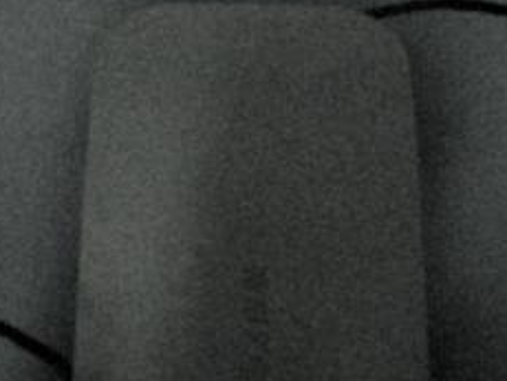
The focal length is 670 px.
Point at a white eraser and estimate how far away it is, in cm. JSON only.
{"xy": [212, 159], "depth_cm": 11.7}
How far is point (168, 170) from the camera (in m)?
0.117
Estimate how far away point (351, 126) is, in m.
0.120
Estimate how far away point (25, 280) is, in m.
0.143
